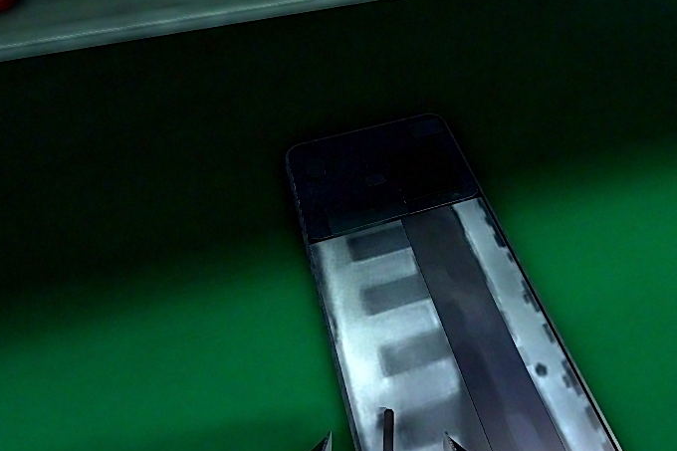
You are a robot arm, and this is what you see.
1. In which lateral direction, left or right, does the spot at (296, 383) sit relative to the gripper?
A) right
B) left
B) left
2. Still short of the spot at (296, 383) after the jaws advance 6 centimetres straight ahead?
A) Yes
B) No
B) No
